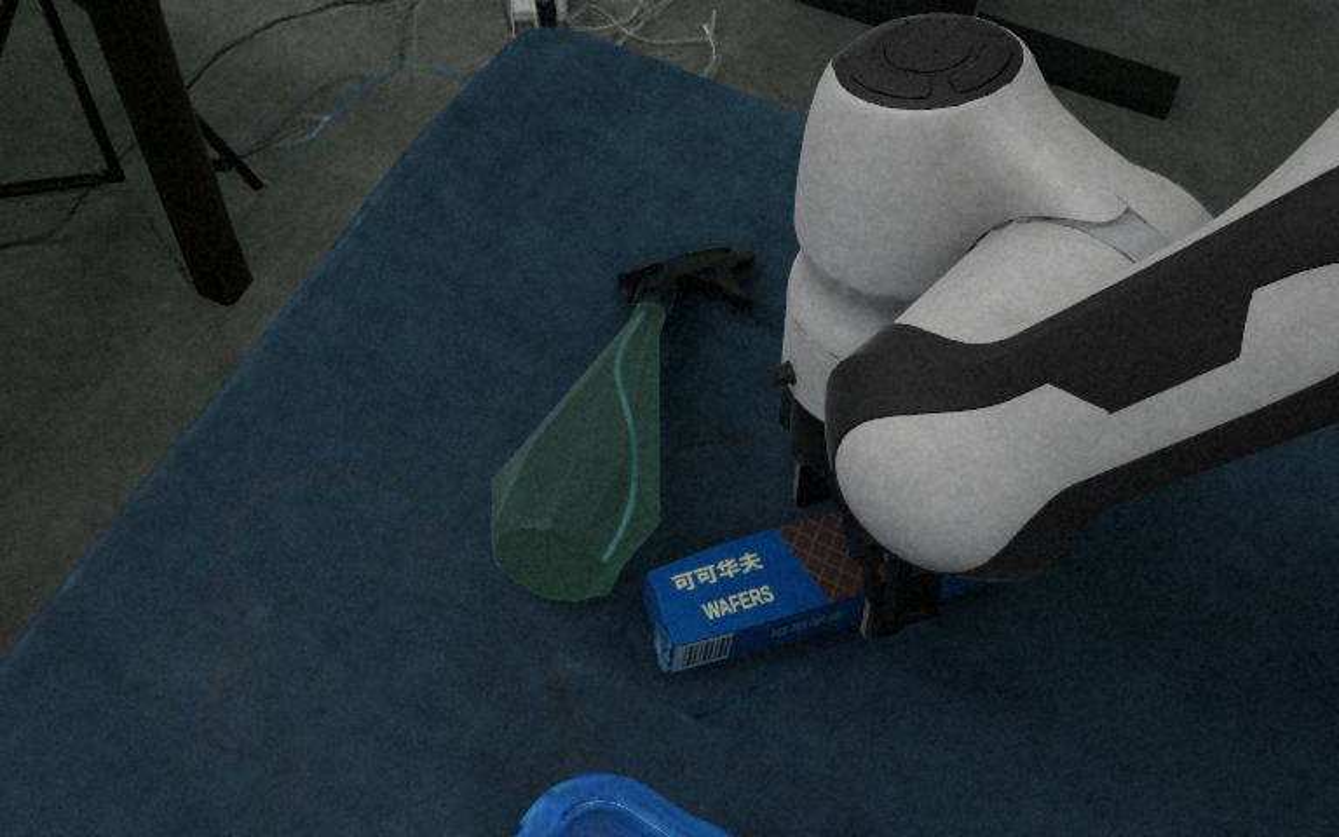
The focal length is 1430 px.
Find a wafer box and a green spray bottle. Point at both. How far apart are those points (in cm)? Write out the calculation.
Wafer box: pixel (729, 611), depth ≈ 76.1 cm
Green spray bottle: pixel (609, 473), depth ≈ 75.7 cm
Gap in the image plane ≈ 9.7 cm
Depth gap = 76.1 - 75.7 = 0.4 cm
Total distance = √(gap in the image plane² + depth gap²) = √(9.7² + 0.4²) = 9.7 cm
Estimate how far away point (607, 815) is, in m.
0.648
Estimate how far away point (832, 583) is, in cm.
77.3
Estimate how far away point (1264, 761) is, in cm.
77.2
